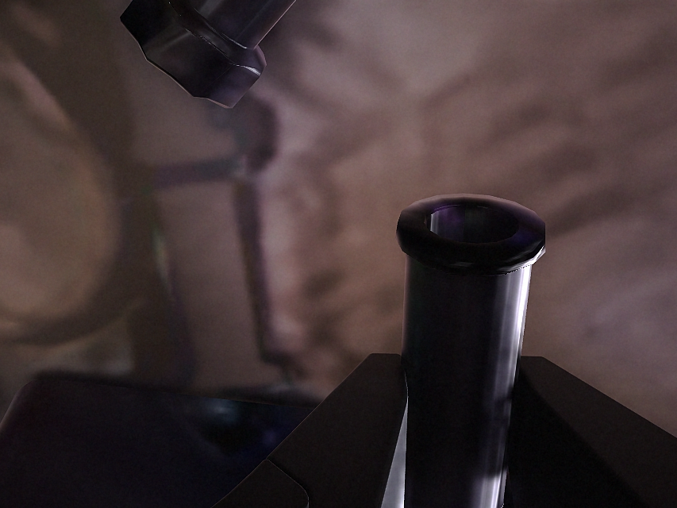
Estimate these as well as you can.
1. Between the point at [345, 490] and the point at [509, 337], which is nearer the lens? Use a full sentence.
Between the point at [509, 337] and the point at [345, 490], the one that comes first in depth is the point at [345, 490].
2. If you stretched a string from the point at [345, 490] straight to the point at [90, 487], how long would it be, in cm? Use a full sentence.
As the crow flies, the point at [345, 490] to the point at [90, 487] is 8.6 cm.
3. Estimate depth: the point at [504, 507]. I need it in cm. Use a full sentence.
The scene depth at the point at [504, 507] is 10.8 cm.
4. Compute the norm of the vector from the point at [509, 337] to the point at [336, 506]. I need it in cm. Use a full sentence.
The Euclidean distance from the point at [509, 337] to the point at [336, 506] measures 3.5 cm.
5. How far is the point at [622, 477] located from the point at [504, 507], in cm? Use a full sentence.
The real-world distance between the point at [622, 477] and the point at [504, 507] is approximately 3.9 cm.
6. camera to the point at [622, 477] longer than camera to the point at [90, 487]?
No.
